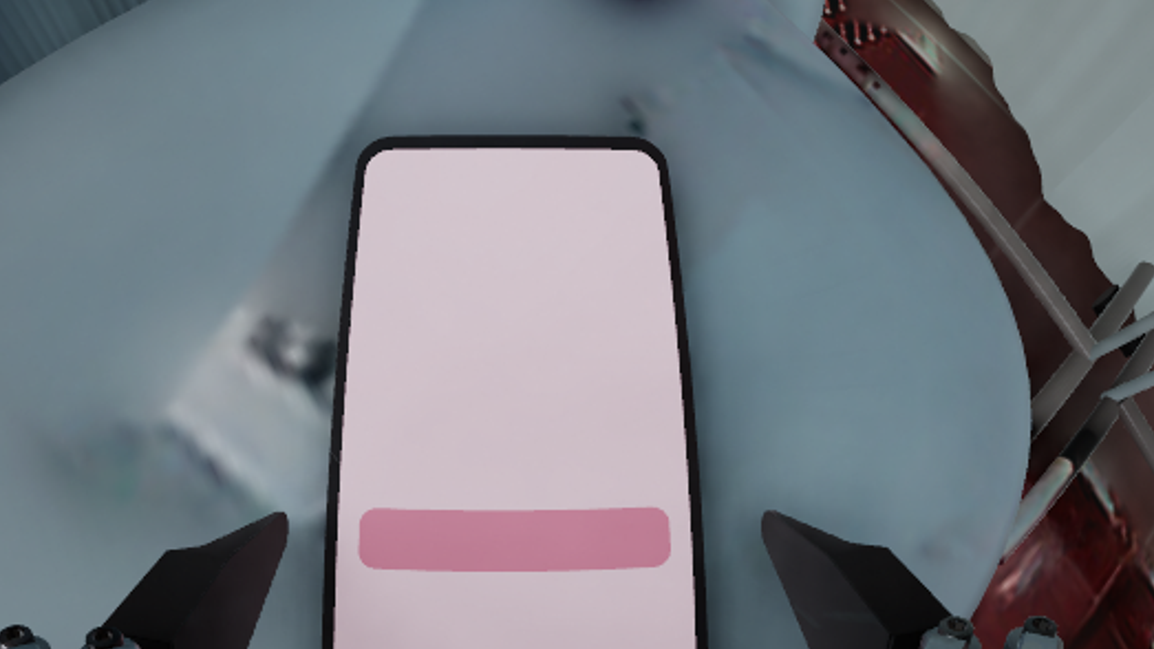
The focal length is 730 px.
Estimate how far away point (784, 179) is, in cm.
20.6
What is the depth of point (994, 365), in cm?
18.5
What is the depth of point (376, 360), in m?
0.171
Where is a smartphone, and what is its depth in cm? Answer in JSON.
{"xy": [574, 630], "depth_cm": 14.4}
